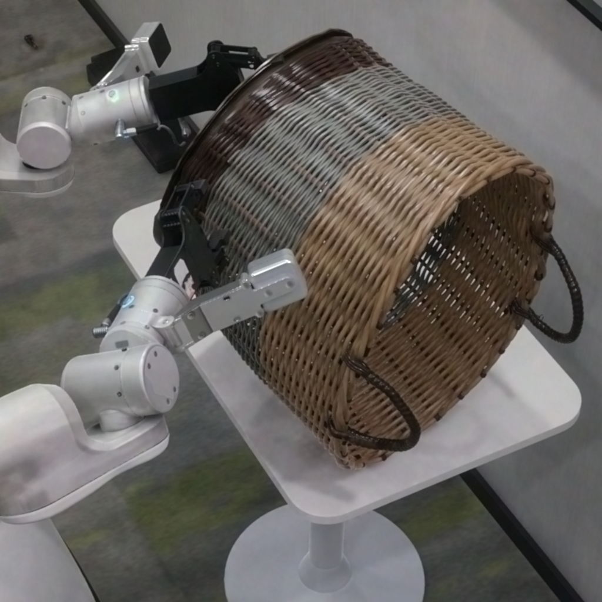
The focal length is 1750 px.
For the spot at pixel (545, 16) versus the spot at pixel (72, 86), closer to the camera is the spot at pixel (545, 16).
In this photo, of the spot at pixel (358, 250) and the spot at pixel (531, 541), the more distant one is the spot at pixel (531, 541).
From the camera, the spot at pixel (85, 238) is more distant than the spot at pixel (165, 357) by 1.65 m.
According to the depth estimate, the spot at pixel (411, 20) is 2.45 m from the camera.
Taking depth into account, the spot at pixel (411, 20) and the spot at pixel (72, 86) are 1.18 m apart.
